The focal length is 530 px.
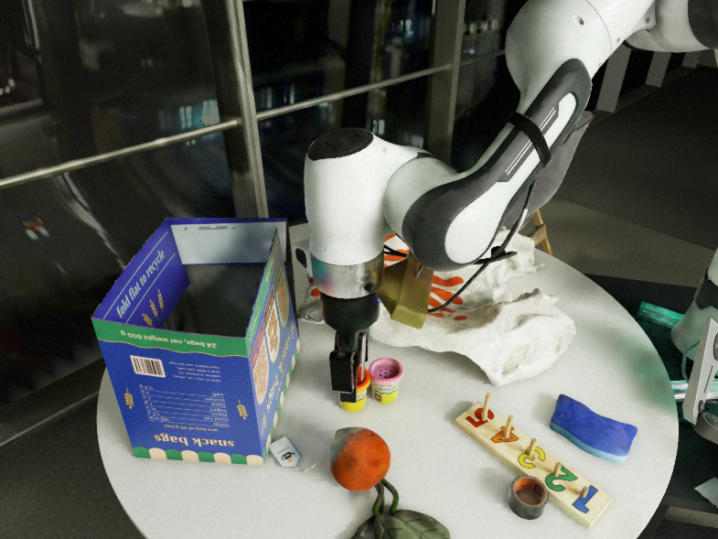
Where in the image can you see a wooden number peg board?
(477, 421)

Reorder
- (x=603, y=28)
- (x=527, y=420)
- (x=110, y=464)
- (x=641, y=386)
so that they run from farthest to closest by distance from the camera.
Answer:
1. (x=641, y=386)
2. (x=527, y=420)
3. (x=110, y=464)
4. (x=603, y=28)

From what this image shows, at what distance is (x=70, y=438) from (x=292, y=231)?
4.808 feet

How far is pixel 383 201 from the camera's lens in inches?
23.69

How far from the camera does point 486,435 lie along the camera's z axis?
71.0cm

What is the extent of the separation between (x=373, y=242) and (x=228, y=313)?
36.3 centimetres

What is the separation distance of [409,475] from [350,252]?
0.31 metres

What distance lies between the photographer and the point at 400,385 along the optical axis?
0.81 meters

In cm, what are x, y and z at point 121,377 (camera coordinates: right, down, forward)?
(-27.4, 12.6, 62.9)

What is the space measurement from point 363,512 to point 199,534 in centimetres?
19.2

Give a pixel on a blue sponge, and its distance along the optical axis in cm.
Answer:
(579,418), 72.5 cm

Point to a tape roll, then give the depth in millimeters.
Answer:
[517, 484], 639 millimeters

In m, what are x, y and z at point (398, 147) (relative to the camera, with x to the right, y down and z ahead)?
(0.044, -0.134, 0.592)

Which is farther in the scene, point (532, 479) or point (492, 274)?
point (492, 274)

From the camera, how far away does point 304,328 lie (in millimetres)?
931

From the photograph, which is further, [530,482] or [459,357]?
[459,357]

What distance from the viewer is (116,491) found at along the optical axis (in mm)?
666

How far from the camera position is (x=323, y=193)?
0.56 meters

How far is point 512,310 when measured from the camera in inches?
32.11

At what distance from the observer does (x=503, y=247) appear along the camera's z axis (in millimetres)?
557
